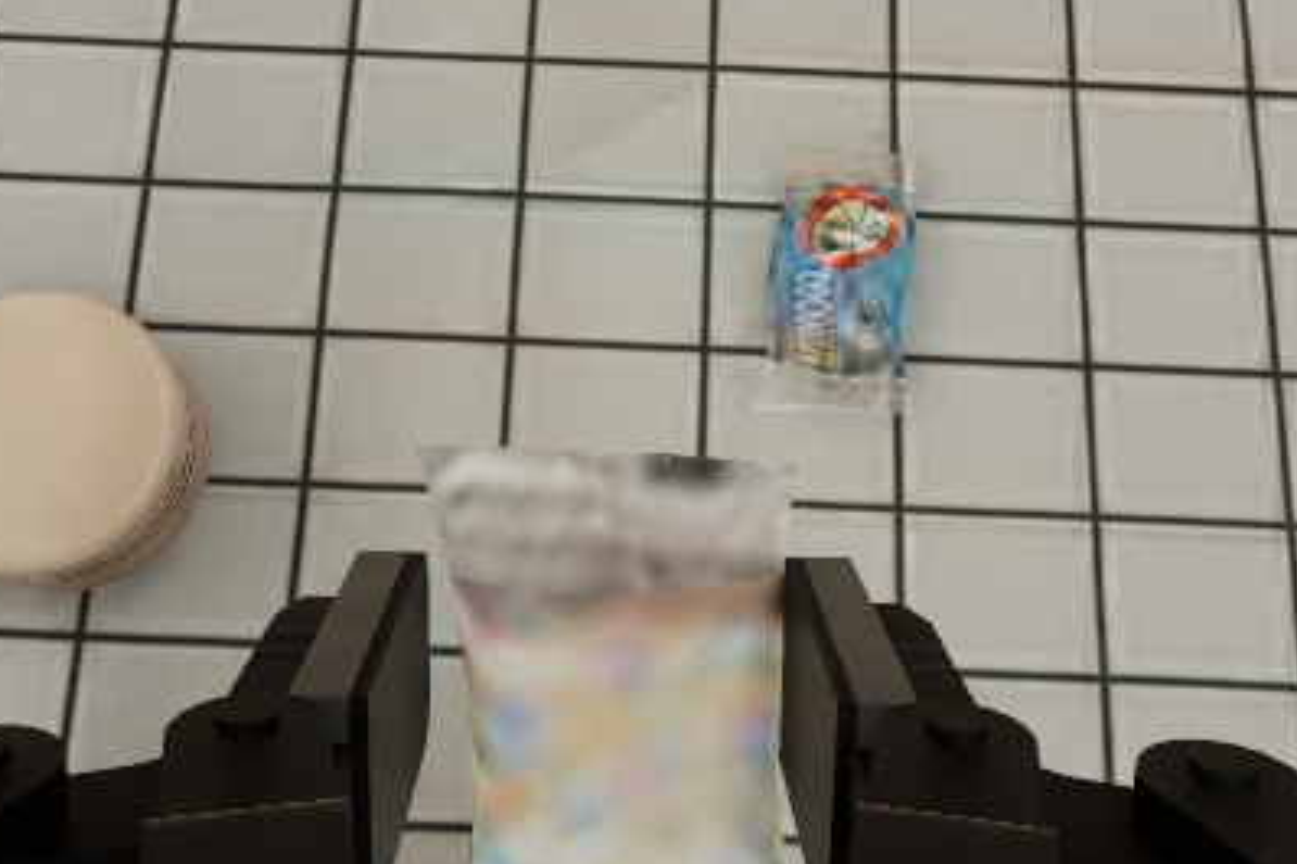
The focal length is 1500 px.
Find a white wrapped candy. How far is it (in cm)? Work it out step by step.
Location: (591, 683)
Edges: (466, 717), (778, 725)
Size in the image = sqrt((778 - 466)^2 + (725 - 717)^2) = 312 px
Physical size ≈ 3.2 cm
Distance from the camera = focal length * physical size / size in the image = 1500 * 3.2 / 312 = 15.4 cm
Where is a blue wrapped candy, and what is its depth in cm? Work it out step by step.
Location: (855, 285)
Edges: (832, 410), (845, 150)
Size in the image = sqrt((845 - 832)^2 + (410 - 150)^2) = 260 px
Physical size ≈ 6.9 cm
Distance from the camera = focal length * physical size / size in the image = 1500 * 6.9 / 260 = 39.8 cm
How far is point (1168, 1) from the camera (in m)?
0.40
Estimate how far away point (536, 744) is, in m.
0.15
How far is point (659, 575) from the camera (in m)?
0.15
